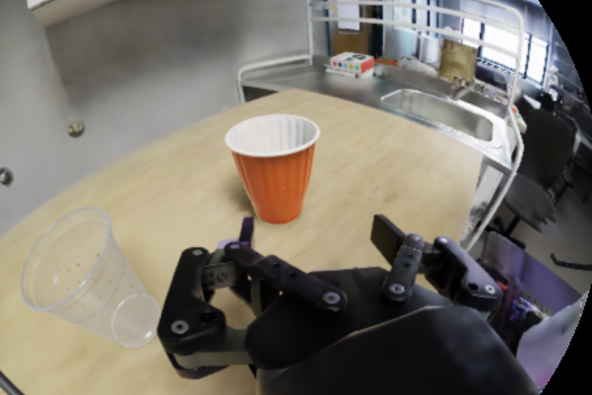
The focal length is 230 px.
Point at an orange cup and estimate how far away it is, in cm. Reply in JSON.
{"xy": [263, 161], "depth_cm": 21.0}
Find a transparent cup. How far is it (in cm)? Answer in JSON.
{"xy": [73, 245], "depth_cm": 16.3}
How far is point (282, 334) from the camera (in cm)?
6.4
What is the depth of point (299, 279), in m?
0.081
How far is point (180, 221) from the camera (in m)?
0.309
